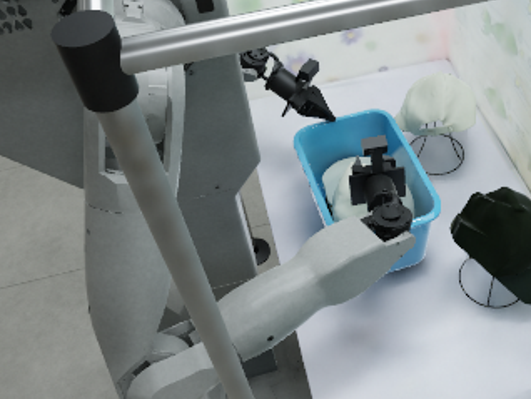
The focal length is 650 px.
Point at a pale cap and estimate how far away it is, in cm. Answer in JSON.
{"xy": [426, 97], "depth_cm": 139.7}
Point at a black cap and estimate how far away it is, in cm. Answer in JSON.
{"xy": [503, 234], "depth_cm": 117.3}
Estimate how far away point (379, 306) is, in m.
1.33
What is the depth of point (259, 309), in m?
0.96
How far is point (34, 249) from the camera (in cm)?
240.3
